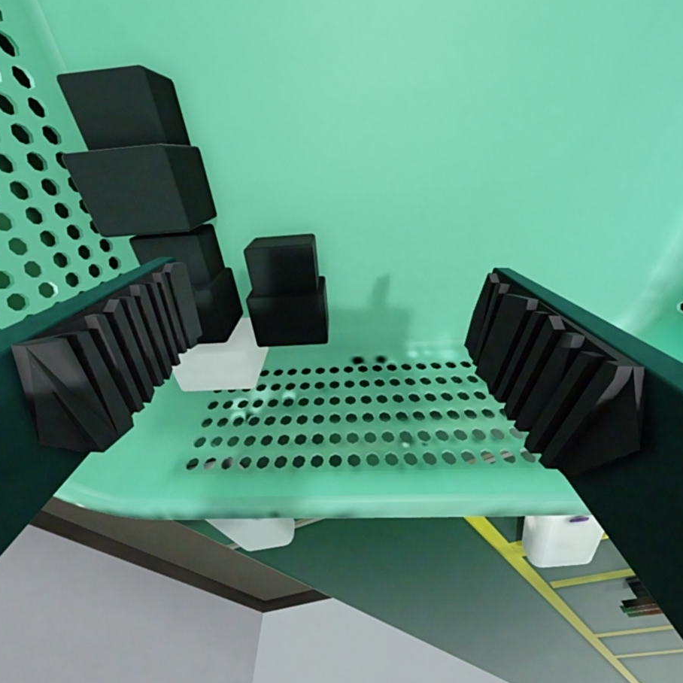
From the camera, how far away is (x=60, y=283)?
0.128 metres

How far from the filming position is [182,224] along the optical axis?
126 millimetres

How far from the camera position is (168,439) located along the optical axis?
167mm

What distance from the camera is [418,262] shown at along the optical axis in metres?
0.179

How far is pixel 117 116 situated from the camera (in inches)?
4.41

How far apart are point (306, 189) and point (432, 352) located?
0.456 feet

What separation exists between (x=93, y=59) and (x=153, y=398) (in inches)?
7.01

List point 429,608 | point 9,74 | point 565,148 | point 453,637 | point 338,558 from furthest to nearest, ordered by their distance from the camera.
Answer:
1. point 453,637
2. point 429,608
3. point 338,558
4. point 565,148
5. point 9,74

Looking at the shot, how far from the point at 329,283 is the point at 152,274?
13.0 centimetres

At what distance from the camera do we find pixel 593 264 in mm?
184

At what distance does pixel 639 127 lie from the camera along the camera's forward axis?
145mm

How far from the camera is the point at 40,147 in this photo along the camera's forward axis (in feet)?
0.383

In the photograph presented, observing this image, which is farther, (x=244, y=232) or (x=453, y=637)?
(x=453, y=637)

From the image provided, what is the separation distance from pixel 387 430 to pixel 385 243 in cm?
11.3

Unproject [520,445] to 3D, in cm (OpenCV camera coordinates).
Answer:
(9.6, 5.6, 16.0)

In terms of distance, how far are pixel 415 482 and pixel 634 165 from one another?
0.201m

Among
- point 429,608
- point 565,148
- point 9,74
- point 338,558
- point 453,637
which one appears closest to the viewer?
point 9,74

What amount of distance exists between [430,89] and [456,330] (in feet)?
0.464

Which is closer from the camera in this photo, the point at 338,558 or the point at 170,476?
the point at 170,476

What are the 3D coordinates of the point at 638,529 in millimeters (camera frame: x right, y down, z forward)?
(40, 25, 41)

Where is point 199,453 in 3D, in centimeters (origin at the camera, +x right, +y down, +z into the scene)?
(-8.4, 6.5, 16.2)

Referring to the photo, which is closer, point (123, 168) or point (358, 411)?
point (123, 168)

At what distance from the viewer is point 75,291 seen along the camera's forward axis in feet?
0.444
